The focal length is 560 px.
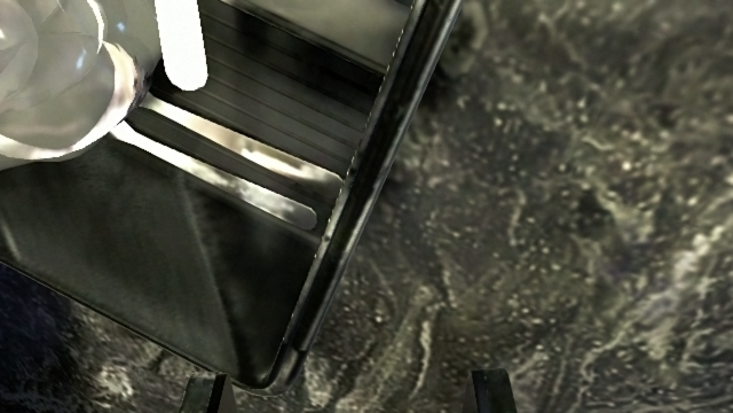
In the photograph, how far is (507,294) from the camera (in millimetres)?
240

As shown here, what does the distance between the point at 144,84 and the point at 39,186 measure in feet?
0.256

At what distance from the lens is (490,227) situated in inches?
8.89

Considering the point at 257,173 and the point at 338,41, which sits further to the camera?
the point at 257,173

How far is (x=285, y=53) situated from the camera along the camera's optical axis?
0.211 m

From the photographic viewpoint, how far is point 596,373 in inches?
9.71

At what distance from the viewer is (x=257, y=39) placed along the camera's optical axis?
0.695 feet

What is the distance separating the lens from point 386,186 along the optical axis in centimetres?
23.2

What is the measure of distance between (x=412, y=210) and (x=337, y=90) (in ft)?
0.193

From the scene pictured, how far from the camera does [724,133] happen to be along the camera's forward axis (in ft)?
0.593

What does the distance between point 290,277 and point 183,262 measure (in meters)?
0.043

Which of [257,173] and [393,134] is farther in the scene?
[257,173]

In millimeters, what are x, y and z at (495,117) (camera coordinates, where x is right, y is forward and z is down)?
(46, 202, -32)

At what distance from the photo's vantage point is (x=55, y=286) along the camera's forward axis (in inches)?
7.86

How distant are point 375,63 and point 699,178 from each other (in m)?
0.123

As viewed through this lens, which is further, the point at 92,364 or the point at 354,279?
the point at 92,364

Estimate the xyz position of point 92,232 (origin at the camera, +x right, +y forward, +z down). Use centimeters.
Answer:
(-10.8, 22.0, 1.0)
